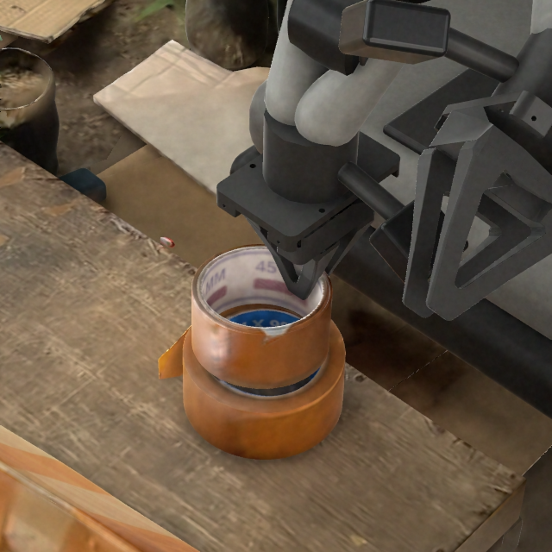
What is the depth value of the orange tape roll seen at (x=280, y=364)?
A) 507 mm
B) 1099 mm
C) 234 mm
Answer: B
Compare the depth of the point at (x=509, y=220) and the point at (x=263, y=216). Which is farther?
A) the point at (x=263, y=216)
B) the point at (x=509, y=220)
Answer: A
Work out whether the point at (x=466, y=261) or the point at (x=222, y=423) is the more distant one.
A) the point at (x=466, y=261)
B) the point at (x=222, y=423)
Answer: B
Tell me the distance from the camera to the point at (x=473, y=32).
A) 1597 mm
B) 3185 mm
C) 12663 mm
D) 6350 mm
Answer: A
which one closer to camera, the point at (x=239, y=65) or the point at (x=97, y=504)?
A) the point at (x=239, y=65)
B) the point at (x=97, y=504)
Answer: B
If you stretched a string from the point at (x=466, y=261) straight to the orange tape roll seen at (x=280, y=364), how long would it be?
A) 166 mm
B) 251 mm
Answer: B
